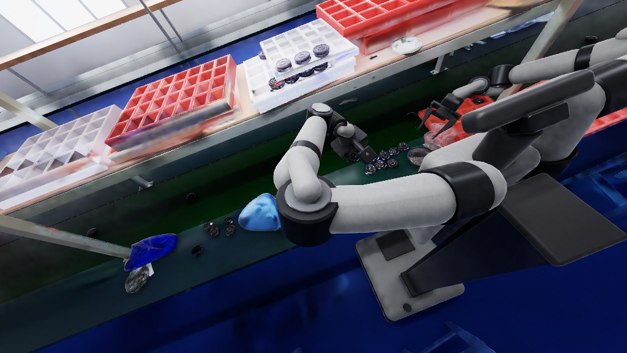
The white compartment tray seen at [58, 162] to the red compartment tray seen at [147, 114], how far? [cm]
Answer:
34.2 cm
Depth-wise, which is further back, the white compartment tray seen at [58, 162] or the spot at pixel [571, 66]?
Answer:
the white compartment tray seen at [58, 162]
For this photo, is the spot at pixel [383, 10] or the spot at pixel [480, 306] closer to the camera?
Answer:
the spot at pixel [383, 10]
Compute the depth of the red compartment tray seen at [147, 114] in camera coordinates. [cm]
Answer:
62.7 cm
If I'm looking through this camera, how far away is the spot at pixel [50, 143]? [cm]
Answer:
70.5 cm
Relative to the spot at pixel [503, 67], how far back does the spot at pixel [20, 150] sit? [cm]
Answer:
13.7 cm
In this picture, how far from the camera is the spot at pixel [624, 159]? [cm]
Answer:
112.6 cm
